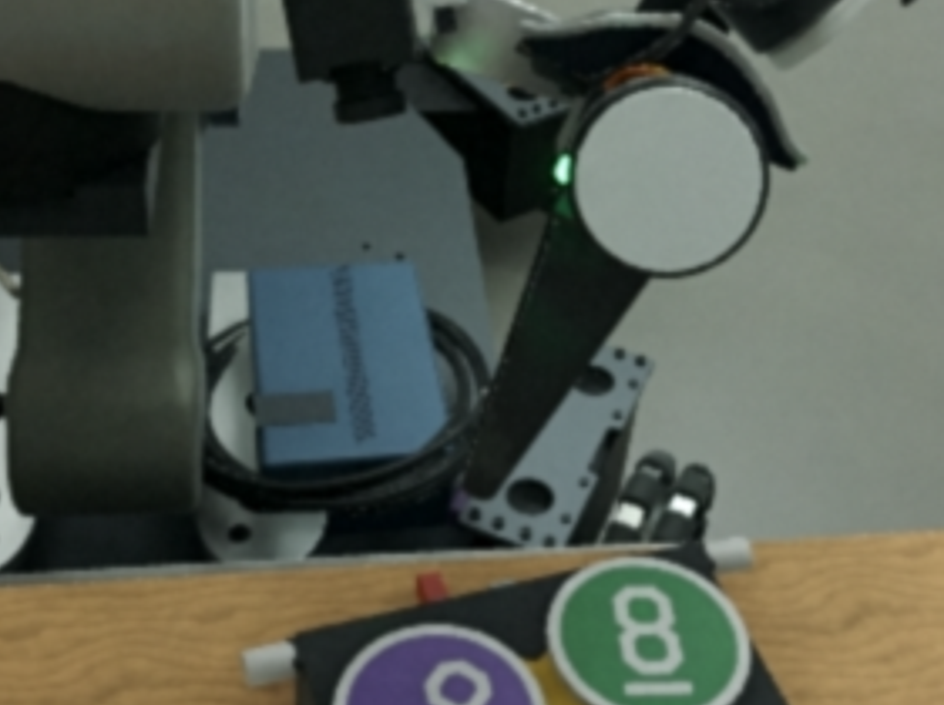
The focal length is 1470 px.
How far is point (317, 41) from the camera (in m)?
0.361
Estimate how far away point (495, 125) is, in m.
1.164
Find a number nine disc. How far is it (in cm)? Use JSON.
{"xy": [438, 699], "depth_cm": 42.9}
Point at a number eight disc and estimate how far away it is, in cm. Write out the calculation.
Location: (609, 639)
Edge pixels: (547, 646), (748, 646)
Apparent span = 748 - 547 = 201 px
Actual span ≈ 6.2 cm
Distance from the camera = focal length * actual span / apparent span = 1470 * 6.2 / 201 = 45.3 cm
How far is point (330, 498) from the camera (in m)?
0.760
